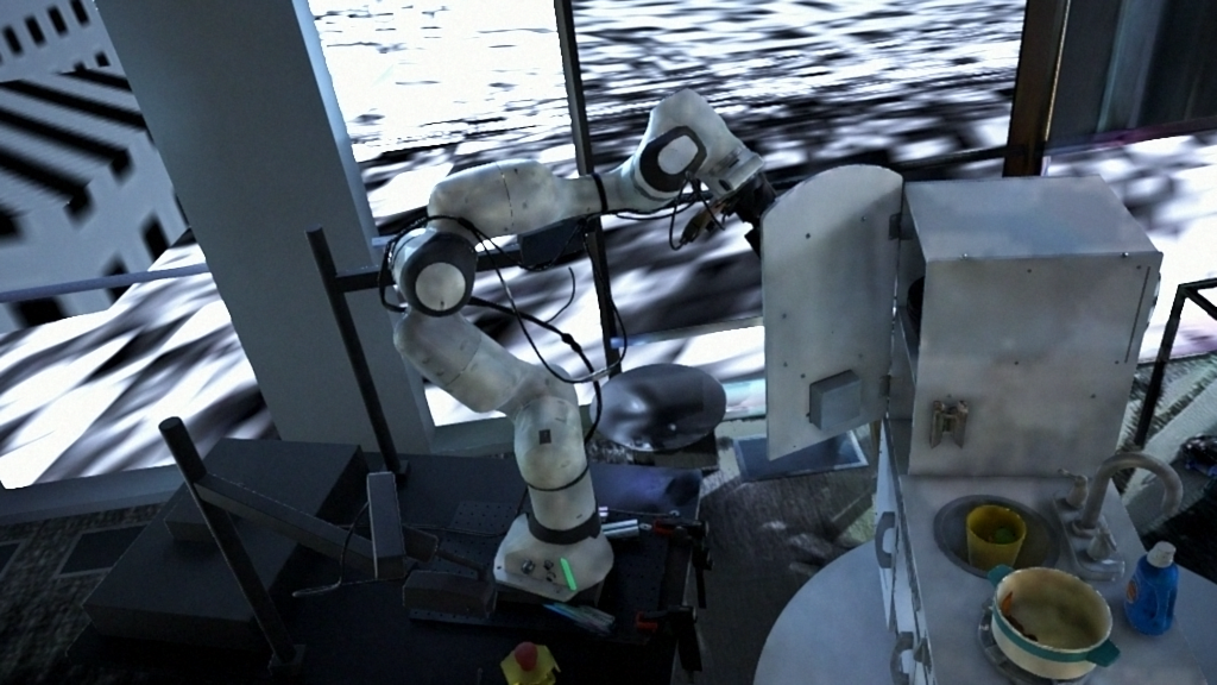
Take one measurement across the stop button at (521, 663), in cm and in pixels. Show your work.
True span ≈ 9.4 cm
Edges: (500, 663), (555, 663)
Span in the image = 555 - 500 = 55 px
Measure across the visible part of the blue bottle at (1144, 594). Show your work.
True span ≈ 6.2 cm
Edges: (1125, 591), (1175, 599)
Span in the image = √((1175 - 1125)² + (599 - 591)²) = 51 px
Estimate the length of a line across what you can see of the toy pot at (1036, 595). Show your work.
True span ≈ 13.2 cm
Edges: (1050, 568), (1059, 678)
Span in the image = √((1059 - 1050)² + (678 - 568)²) = 110 px
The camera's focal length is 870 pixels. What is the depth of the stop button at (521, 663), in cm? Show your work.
Distance from the camera = focal length × true span / span in the image = 870 × 9.4 / 55 = 148.7 cm
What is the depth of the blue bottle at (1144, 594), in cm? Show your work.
Distance from the camera = focal length × true span / span in the image = 870 × 6.2 / 51 = 105.8 cm
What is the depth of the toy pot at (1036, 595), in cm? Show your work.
Distance from the camera = focal length × true span / span in the image = 870 × 13.2 / 110 = 104.4 cm
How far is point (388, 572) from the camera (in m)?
0.947
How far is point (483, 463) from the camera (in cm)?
196.2
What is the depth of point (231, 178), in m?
2.682
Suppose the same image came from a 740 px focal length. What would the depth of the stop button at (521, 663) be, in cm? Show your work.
Distance from the camera = focal length × true span / span in the image = 740 × 9.4 / 55 = 126.5 cm
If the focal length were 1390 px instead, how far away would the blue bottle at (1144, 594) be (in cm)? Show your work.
Distance from the camera = focal length × true span / span in the image = 1390 × 6.2 / 51 = 169.0 cm
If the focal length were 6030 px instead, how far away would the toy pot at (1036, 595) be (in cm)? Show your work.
Distance from the camera = focal length × true span / span in the image = 6030 × 13.2 / 110 = 723.6 cm
